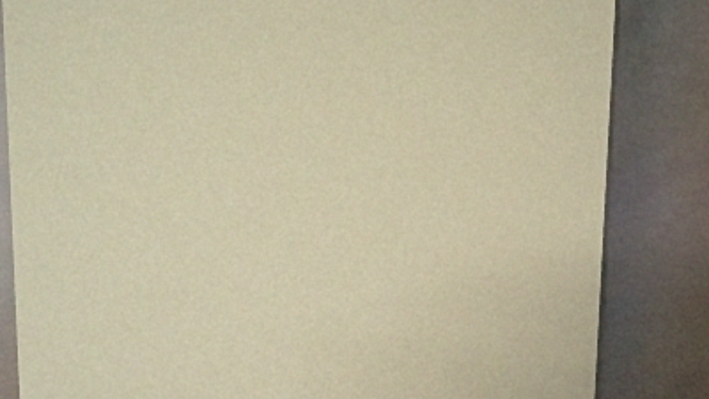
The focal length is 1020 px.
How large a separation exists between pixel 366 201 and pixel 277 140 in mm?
15

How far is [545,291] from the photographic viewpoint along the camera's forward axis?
144 millimetres

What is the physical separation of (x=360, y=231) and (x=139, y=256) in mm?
31

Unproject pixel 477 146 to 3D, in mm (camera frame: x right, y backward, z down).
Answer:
(17, -142, -7)

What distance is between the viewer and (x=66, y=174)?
140 millimetres

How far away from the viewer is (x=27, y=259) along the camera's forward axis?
0.461 feet

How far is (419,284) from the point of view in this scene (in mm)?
143

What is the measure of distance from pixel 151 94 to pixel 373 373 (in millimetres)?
50

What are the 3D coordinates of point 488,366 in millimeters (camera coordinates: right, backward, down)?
(19, -145, 24)

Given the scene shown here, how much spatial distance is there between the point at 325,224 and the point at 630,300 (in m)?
0.045

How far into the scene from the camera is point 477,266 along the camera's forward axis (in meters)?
0.143

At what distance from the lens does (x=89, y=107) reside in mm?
139

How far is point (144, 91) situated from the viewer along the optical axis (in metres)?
0.139

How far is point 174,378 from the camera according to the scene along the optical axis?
14.3cm

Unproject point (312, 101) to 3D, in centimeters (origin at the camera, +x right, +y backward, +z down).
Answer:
(-0.6, -14.0, -1.3)

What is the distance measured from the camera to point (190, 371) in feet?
0.469
